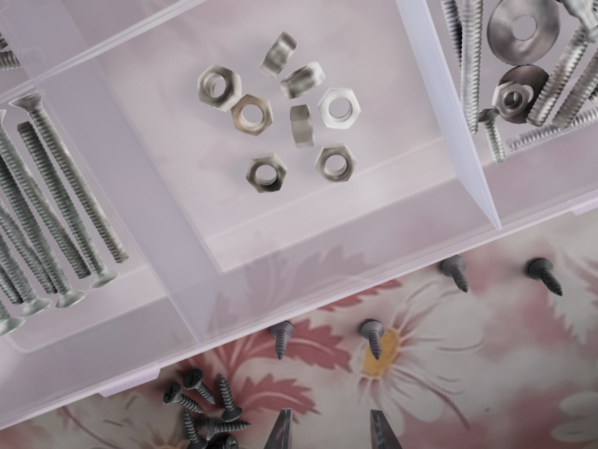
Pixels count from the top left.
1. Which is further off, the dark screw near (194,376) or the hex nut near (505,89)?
The dark screw.
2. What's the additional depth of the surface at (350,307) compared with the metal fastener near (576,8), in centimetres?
~5.2 cm.
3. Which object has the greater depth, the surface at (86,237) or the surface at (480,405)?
The surface at (480,405).
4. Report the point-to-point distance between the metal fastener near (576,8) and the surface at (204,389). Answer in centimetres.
~16.0 cm.
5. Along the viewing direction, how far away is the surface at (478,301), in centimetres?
~17.0 cm.
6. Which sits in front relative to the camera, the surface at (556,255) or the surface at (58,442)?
The surface at (556,255).
